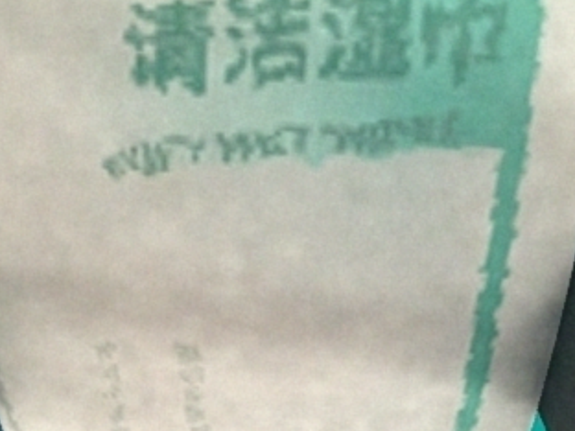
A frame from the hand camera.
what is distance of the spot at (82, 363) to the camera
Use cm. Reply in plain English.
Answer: 7.3cm from the camera.
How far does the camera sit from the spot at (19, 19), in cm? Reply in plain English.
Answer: About 5.7cm from the camera.
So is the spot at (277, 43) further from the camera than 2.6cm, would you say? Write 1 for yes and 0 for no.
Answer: 1
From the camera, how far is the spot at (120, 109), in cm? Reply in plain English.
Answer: Roughly 6.0cm from the viewpoint.
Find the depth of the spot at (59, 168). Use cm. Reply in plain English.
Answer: I'd estimate 6.3cm.
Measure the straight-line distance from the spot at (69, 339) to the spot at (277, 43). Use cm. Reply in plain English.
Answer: That's roughly 4.1cm.
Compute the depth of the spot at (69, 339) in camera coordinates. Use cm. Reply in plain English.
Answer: The camera is 7.2cm from the spot at (69, 339).
